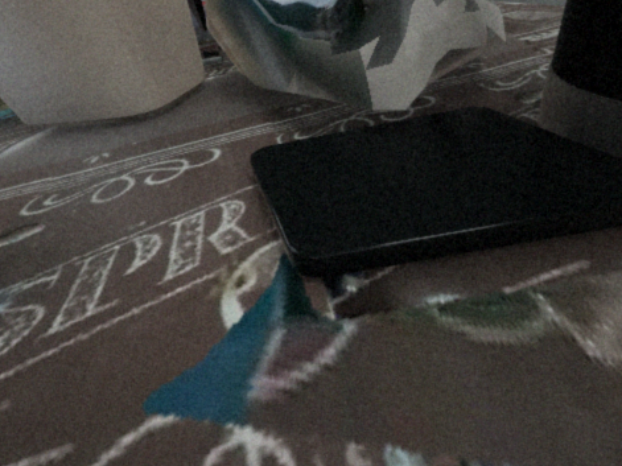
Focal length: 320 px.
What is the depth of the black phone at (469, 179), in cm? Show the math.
Physical size: about 10.2 cm
Edges: (271, 213), (611, 155)
Size in pixels = sqrt((611 - 271)^2 + (213 - 155)^2) = 345 px
Distance = focal length * physical size / size in pixels = 320 * 10.2 / 345 = 9.5 cm
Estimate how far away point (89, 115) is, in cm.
21.9
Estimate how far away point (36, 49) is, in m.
0.191
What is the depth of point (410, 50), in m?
0.115
